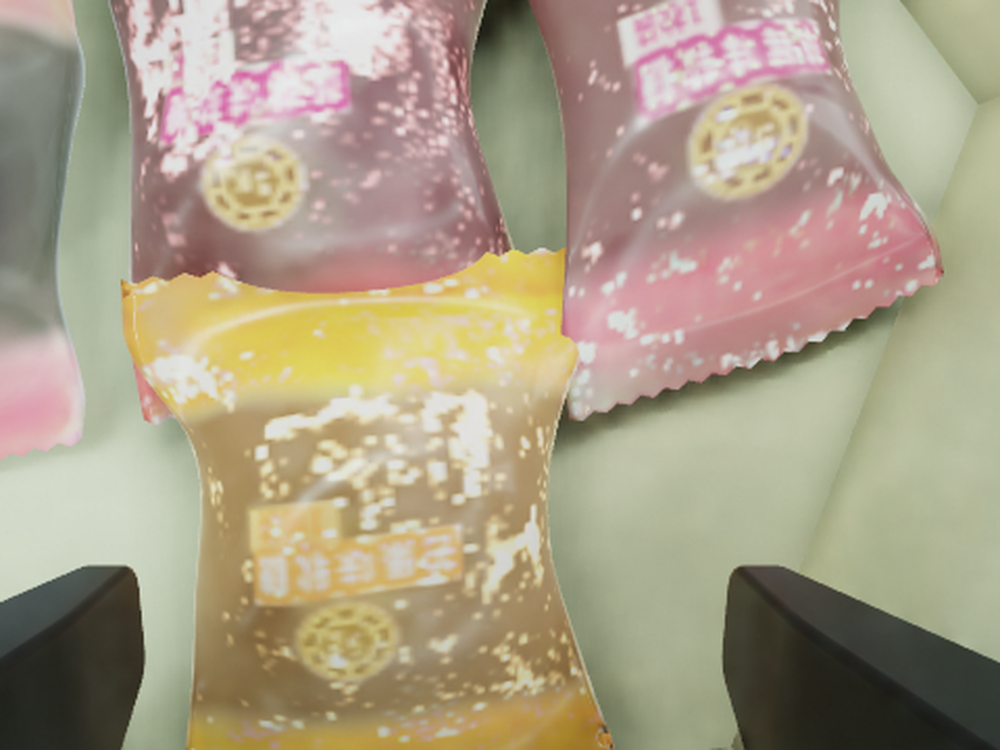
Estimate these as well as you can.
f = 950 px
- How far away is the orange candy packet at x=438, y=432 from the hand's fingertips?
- ~2.8 cm
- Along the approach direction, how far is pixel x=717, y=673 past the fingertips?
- ~4.4 cm
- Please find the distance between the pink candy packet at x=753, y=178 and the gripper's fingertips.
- ~6.5 cm
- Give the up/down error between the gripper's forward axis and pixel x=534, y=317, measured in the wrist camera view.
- 1.8 cm up
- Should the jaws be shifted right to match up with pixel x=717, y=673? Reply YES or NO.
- YES
